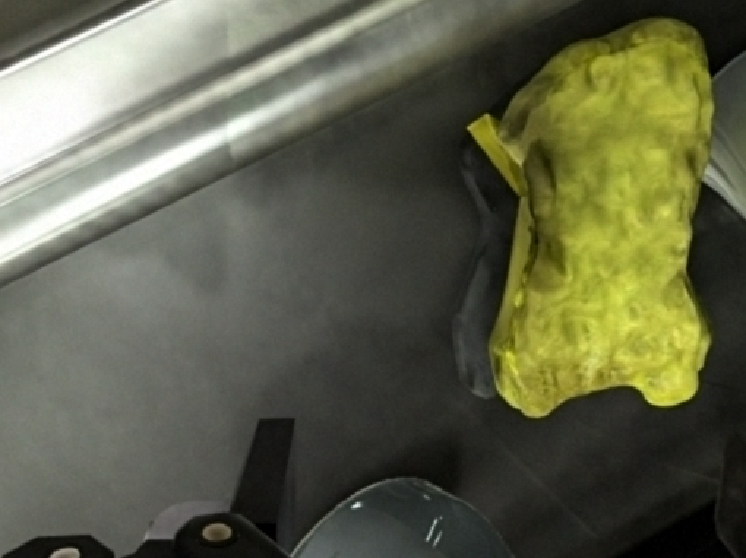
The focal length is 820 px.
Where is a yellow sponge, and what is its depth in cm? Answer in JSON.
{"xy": [537, 287], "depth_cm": 20.8}
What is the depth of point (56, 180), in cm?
18.3
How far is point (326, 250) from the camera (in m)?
0.214
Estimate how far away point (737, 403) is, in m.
0.270
